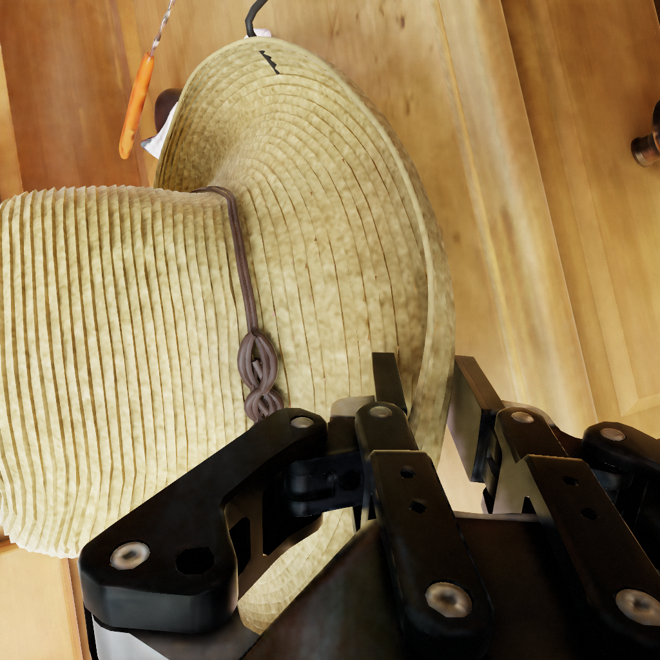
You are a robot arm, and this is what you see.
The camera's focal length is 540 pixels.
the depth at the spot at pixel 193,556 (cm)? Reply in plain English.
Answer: I'd estimate 8.4 cm.
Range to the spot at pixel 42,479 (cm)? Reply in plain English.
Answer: Maybe 18.1 cm.
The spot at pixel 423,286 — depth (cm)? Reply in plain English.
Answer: It's about 18.1 cm away.
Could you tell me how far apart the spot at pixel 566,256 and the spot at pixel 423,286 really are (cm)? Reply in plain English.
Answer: About 7.2 cm, straight-line.
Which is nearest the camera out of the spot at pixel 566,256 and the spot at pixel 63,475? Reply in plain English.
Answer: Pretty sure it's the spot at pixel 63,475.
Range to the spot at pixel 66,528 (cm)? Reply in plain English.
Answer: The camera is 18.6 cm from the spot at pixel 66,528.
